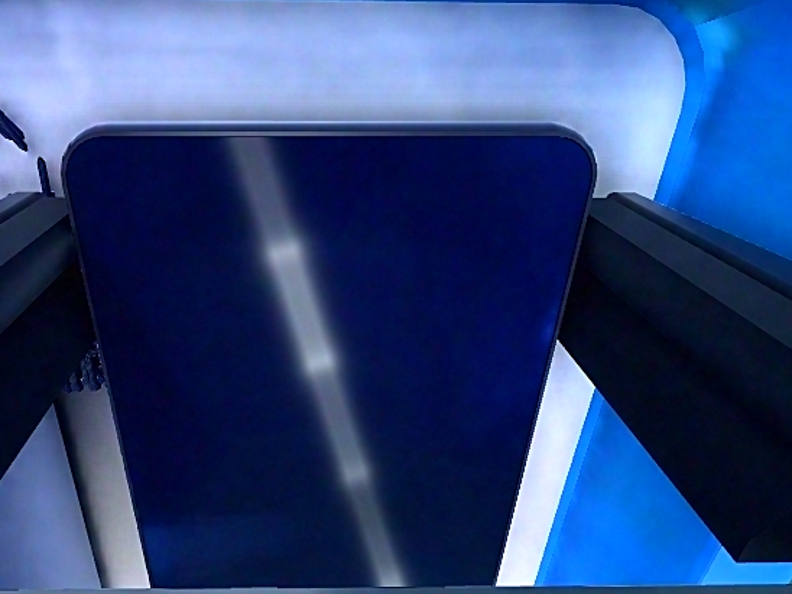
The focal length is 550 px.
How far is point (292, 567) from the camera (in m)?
0.118
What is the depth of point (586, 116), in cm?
8.9
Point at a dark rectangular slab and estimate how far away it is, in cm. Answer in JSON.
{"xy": [291, 395], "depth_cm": 9.6}
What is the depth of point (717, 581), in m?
0.098
